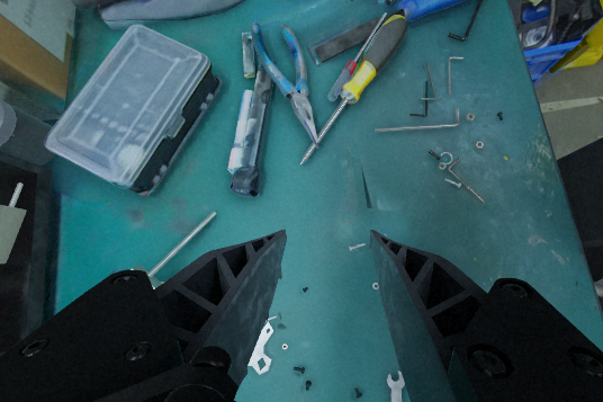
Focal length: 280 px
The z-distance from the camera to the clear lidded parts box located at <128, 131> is 265 mm.
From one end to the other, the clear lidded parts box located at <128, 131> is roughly 154 mm.
